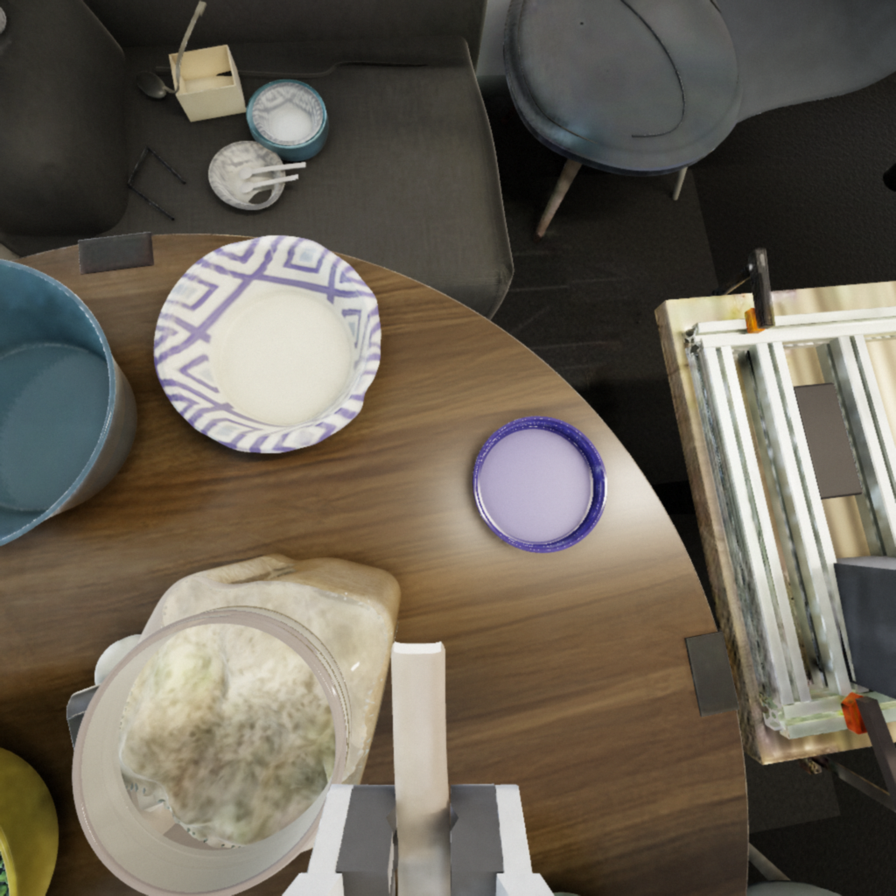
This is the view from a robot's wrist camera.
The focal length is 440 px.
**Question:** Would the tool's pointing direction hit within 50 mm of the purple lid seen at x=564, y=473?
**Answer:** No.

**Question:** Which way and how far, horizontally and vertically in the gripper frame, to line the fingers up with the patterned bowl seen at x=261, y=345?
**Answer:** 134 mm left, 89 mm up.

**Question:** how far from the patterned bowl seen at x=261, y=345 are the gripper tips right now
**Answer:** 304 mm.

